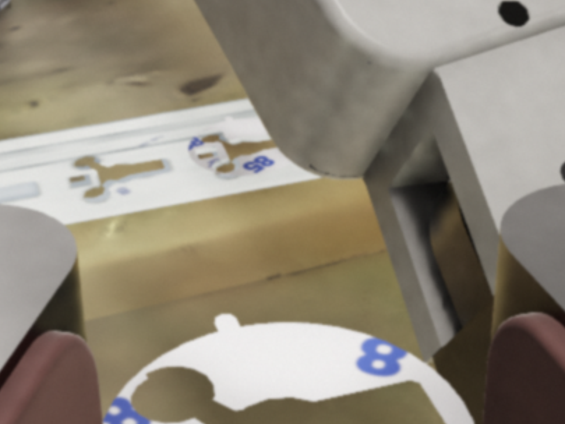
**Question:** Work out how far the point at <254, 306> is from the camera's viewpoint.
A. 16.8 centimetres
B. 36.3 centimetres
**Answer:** B

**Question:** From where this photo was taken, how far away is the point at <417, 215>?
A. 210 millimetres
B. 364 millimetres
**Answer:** A

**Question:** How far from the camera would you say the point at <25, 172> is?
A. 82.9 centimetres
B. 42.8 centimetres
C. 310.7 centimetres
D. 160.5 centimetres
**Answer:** B

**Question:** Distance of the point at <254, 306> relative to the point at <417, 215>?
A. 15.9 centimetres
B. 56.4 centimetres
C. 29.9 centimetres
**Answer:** A

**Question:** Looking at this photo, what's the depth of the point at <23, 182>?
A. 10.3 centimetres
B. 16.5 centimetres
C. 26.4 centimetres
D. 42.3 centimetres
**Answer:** D

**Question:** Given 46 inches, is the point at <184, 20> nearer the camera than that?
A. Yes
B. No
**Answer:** A

